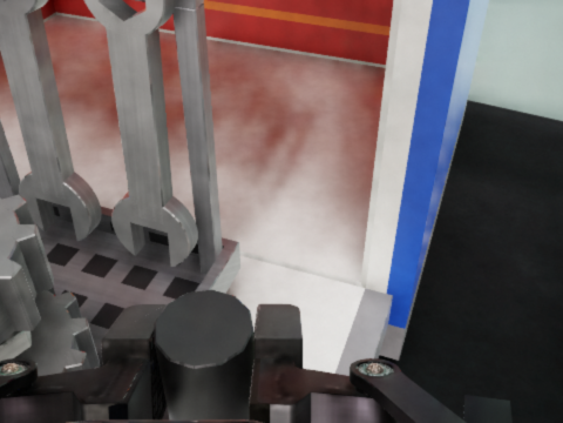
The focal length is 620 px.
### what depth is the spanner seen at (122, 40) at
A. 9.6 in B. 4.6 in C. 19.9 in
B.

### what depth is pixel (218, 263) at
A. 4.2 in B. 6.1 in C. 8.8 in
B.

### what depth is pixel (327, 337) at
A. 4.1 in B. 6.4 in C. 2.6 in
B.

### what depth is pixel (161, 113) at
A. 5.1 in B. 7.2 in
A.

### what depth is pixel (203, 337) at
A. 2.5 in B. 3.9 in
B.

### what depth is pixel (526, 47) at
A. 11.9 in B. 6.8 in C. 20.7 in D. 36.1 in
A.

